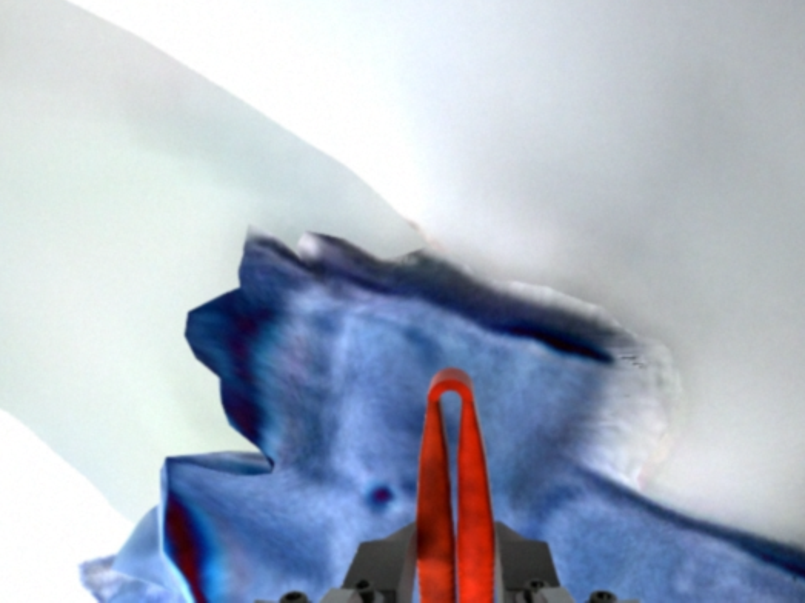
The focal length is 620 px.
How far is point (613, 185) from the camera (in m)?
0.204
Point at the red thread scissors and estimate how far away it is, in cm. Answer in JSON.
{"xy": [482, 557], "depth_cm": 18.0}
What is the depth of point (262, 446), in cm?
17.9
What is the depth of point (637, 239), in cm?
21.1
